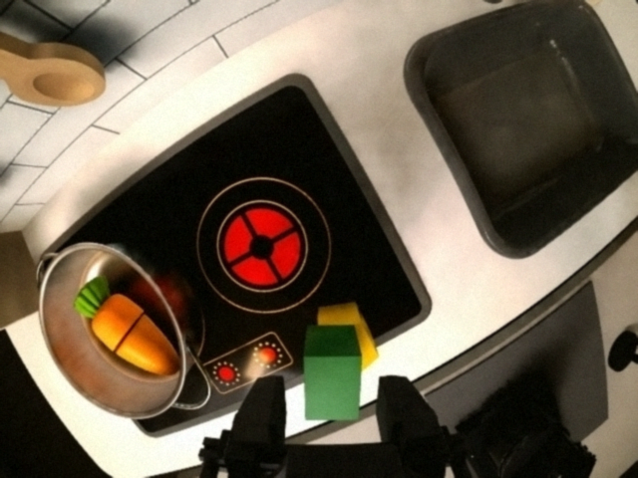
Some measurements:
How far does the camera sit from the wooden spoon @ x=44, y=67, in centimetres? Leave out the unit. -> 8.0
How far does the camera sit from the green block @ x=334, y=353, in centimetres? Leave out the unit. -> 14.4
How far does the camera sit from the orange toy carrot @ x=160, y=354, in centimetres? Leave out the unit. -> 19.8
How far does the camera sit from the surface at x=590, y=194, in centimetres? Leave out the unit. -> 21.2
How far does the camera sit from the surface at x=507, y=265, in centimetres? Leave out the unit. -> 21.8
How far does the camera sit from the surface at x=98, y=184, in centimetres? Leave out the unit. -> 21.4
